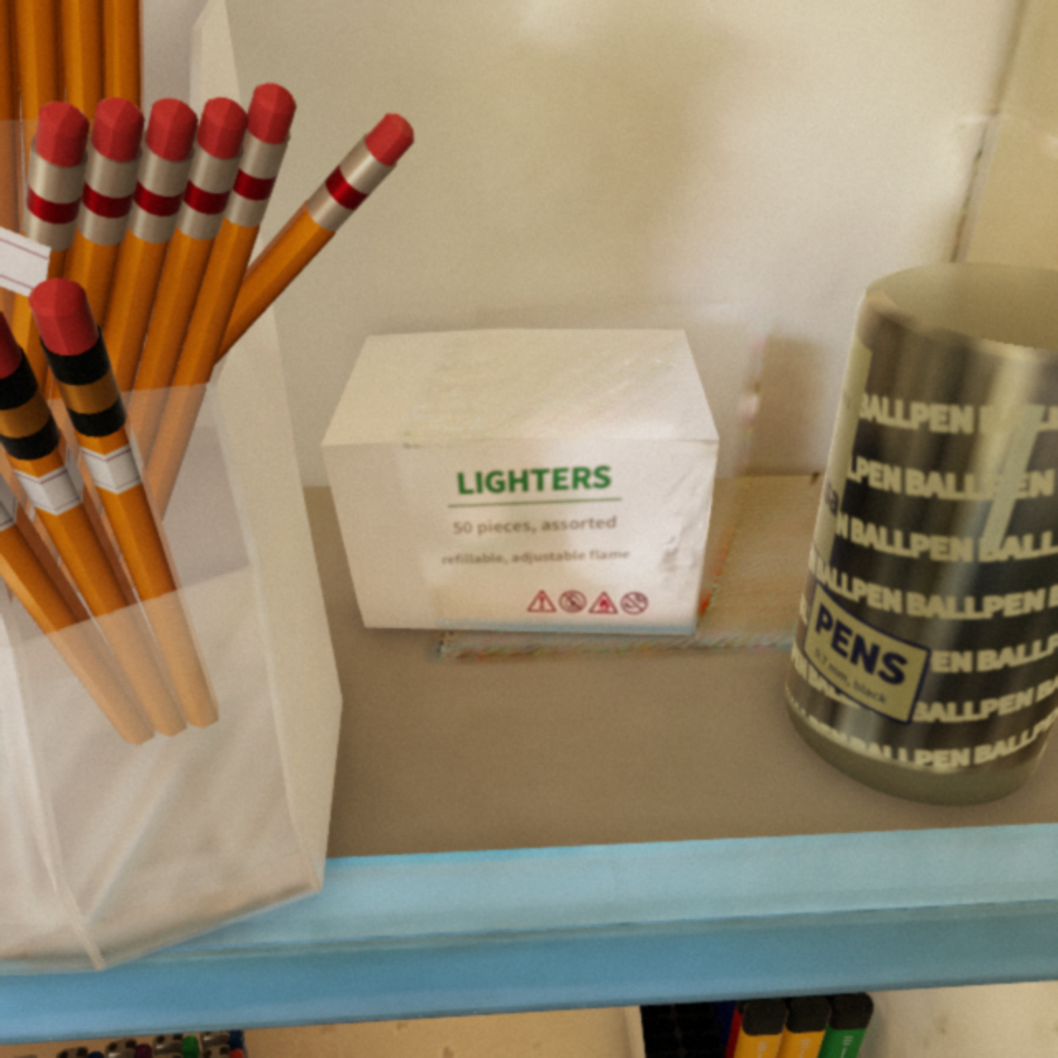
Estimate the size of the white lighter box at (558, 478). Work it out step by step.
True size: about 13.9 cm
Edges: (327, 473), (714, 483)
Apparent size = sqrt((714 - 327)^2 + (483 - 473)^2) = 387 px
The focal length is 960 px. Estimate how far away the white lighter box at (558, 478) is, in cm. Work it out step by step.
Depth = focal length * true size / apparent size = 960 * 13.9 / 387 = 34.5 cm
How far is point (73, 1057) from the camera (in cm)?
53.7
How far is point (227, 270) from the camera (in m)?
0.172
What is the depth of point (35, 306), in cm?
14.1
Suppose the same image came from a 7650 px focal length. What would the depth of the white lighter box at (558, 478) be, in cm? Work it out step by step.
Depth = focal length * true size / apparent size = 7650 * 13.9 / 387 = 274.8 cm
